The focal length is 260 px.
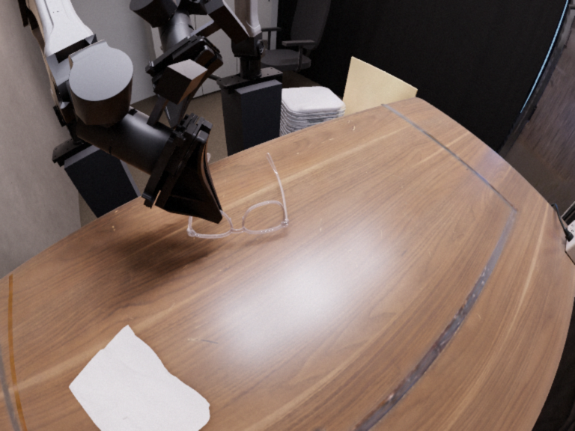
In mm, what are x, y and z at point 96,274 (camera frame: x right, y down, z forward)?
(-283, 87, 301)

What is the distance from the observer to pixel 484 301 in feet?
1.017

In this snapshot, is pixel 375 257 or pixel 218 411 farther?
pixel 375 257

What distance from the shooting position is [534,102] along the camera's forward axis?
3.289ft

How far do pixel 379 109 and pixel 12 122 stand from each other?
1623mm

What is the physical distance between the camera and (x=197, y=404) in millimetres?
219

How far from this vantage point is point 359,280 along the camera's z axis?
330 millimetres

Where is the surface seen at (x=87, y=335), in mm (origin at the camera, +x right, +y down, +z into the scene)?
(-270, 162, 245)

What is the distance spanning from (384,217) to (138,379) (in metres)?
0.426

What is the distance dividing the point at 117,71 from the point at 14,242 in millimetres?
972

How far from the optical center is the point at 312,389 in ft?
0.795

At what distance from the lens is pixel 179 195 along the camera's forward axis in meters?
0.268

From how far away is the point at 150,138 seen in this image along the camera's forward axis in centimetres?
22.4

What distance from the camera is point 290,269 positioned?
336mm

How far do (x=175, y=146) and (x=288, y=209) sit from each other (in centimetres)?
21.6

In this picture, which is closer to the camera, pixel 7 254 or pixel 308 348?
pixel 308 348

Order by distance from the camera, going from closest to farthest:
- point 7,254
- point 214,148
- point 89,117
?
point 89,117 → point 7,254 → point 214,148

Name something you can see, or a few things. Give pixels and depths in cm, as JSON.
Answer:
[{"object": "white tissue", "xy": [125, 378], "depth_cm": 22.2}, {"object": "clear glasses", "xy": [253, 222], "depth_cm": 33.3}]
